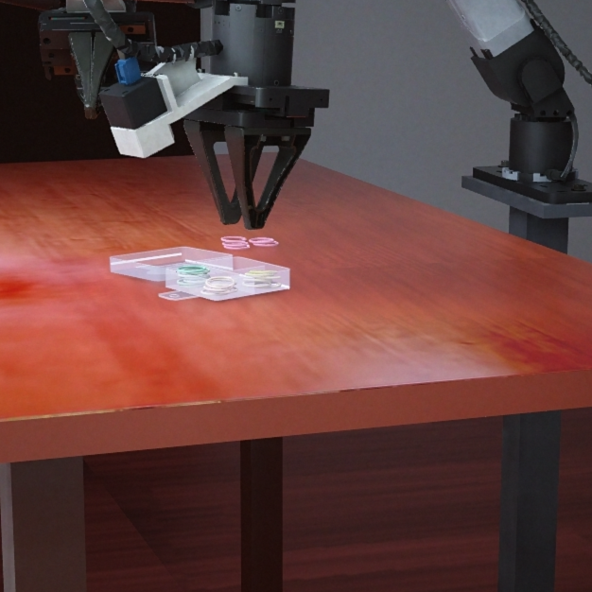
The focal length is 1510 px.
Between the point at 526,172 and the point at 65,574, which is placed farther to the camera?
the point at 526,172

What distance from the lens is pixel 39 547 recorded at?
838mm

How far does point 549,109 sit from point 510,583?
19.43 inches

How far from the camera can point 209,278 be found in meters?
1.025

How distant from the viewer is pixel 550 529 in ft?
5.077

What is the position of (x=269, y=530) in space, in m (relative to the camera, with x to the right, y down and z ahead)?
(-0.031, 0.283, 1.823)

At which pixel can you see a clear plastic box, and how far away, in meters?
(229, 268), 1.085 meters

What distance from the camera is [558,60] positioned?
56.38 inches

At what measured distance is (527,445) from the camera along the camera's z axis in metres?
1.521

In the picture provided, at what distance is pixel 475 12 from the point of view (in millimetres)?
1418

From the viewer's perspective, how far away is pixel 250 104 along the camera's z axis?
1036 millimetres

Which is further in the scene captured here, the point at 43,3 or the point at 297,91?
the point at 43,3

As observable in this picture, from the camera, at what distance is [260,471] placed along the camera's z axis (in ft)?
5.915

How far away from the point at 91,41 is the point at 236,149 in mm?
330

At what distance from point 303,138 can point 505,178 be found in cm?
48.4

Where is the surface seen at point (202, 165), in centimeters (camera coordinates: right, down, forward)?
(-6.5, -9.1, 105.3)

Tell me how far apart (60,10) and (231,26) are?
408 mm

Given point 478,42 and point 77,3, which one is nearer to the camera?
point 77,3
